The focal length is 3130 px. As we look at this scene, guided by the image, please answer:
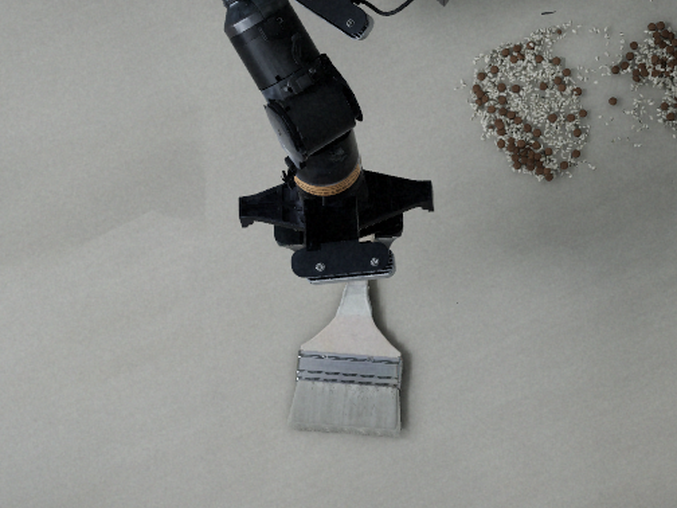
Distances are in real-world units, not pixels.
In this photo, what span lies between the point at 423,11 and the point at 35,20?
0.360 m

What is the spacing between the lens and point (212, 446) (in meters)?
2.791

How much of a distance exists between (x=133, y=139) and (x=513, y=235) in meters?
0.359

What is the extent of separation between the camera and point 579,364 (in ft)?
9.199

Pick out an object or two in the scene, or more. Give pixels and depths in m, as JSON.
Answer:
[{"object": "paint brush", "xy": [336, 398], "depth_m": 2.788}]

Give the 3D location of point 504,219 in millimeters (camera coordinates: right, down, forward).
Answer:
(150, -31, 2843)

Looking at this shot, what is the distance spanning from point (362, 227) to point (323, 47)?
0.314 m

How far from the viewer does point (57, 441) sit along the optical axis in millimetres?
2795

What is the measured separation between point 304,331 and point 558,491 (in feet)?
0.883

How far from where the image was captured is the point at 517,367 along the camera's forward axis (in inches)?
110.42

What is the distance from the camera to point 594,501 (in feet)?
9.084

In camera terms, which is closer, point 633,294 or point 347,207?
point 347,207

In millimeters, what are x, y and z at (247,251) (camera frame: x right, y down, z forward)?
(-82, -2, 2840)

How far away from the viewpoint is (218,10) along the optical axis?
2906 mm

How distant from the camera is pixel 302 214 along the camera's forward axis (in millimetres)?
2638

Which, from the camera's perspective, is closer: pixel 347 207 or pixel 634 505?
pixel 347 207

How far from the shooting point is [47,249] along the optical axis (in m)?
2.846
